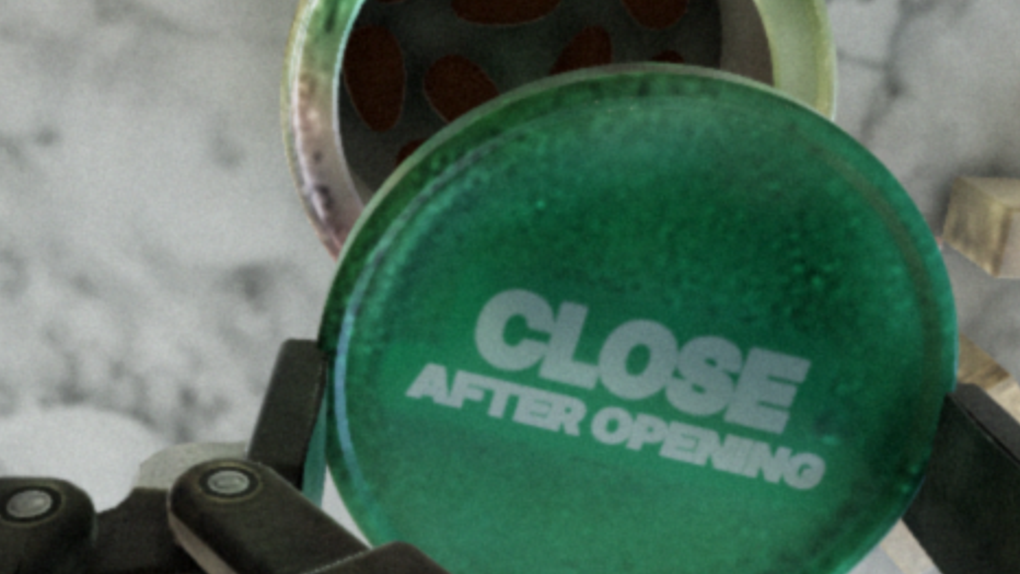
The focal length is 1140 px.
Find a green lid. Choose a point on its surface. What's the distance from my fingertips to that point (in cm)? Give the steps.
Where the fingertips would meet: at (606, 382), depth ≈ 17.2 cm
Green lid: at (633, 270), depth ≈ 14.8 cm
Forward = object depth - fingertip depth = 14.8 - 17.2 = -2.4 cm
Right of the fingertips ≈ -0.1 cm
Down from the fingertips ≈ -1.7 cm
Straight-line distance = √(forward² + right² + down²) = √((-2.4)² + (-0.1)² + (-1.7)²) = 2.9 cm
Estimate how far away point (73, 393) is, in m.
0.266
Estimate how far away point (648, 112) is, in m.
0.141
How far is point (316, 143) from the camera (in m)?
0.185
